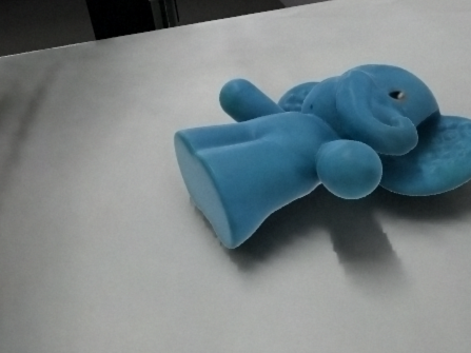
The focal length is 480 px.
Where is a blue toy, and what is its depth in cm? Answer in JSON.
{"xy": [336, 150], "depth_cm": 12.6}
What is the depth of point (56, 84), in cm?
30.7
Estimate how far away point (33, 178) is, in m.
0.206
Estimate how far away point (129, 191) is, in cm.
18.5
